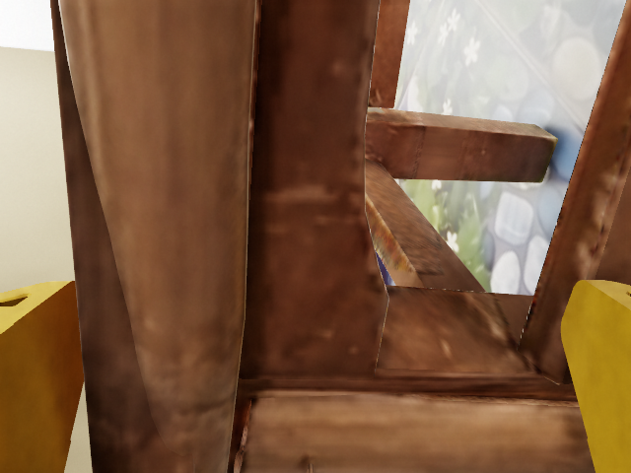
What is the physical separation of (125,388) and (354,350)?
46mm

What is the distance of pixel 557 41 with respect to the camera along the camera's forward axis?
1.156 ft

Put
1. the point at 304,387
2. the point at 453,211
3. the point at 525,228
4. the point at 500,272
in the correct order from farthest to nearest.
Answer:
1. the point at 453,211
2. the point at 500,272
3. the point at 525,228
4. the point at 304,387

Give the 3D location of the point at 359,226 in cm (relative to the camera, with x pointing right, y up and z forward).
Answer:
(0.8, 0.2, 9.7)

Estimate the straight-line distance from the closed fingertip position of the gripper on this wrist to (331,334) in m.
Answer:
0.011

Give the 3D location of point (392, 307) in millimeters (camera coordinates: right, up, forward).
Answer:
(20, -19, 134)

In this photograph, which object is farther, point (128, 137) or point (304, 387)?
point (304, 387)

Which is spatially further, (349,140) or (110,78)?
(349,140)

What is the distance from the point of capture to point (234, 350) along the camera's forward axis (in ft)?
0.298

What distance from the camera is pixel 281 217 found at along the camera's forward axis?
0.297 ft

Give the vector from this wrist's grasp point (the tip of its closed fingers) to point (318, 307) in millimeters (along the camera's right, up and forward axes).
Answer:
(-2, -3, 4)

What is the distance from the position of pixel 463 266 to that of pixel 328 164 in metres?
0.140

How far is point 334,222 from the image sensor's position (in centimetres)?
9.5

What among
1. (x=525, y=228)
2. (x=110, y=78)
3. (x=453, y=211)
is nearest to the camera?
(x=110, y=78)

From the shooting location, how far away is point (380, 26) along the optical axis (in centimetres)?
29.0

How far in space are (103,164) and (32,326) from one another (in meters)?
0.030

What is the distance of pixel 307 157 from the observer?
8.7cm

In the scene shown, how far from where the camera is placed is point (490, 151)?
1.103 feet

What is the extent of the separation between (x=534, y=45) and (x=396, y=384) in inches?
13.34

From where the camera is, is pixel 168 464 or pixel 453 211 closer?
pixel 168 464

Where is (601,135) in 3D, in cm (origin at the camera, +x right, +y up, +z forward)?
(5.8, 2.0, 10.3)

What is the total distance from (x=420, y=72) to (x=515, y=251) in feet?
0.764

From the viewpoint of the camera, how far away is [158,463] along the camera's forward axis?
96mm

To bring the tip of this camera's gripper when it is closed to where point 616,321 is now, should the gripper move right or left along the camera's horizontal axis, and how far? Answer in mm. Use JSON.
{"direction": "right", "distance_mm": 46}

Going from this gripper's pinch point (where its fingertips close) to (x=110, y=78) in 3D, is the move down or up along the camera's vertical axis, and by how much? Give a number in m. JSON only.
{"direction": "up", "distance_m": 0.031}

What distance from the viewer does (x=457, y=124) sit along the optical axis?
0.329 meters

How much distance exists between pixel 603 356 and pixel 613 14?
0.300m
